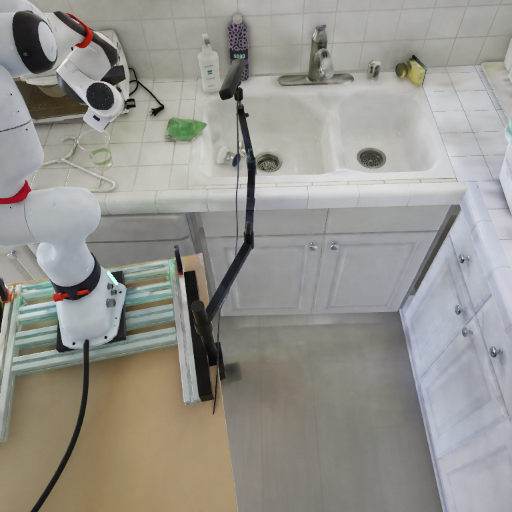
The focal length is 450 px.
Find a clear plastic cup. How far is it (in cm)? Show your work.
Pixel: (100, 155)
Opposite edges: (88, 157), (109, 140)
Size in pixels = sqrt((109 - 88)^2 + (157 - 140)^2) = 27 px
Real size ≈ 8.6 cm
Depth = focal length * real size / size in pixels = 450 * 8.6 / 27 = 143.3 cm
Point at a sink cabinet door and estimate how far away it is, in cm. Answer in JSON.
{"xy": [346, 259], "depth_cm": 169.0}
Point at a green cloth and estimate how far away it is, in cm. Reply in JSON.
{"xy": [175, 133], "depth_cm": 152.2}
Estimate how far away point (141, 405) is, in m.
1.097
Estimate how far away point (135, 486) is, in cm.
99.6
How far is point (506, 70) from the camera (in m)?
1.678
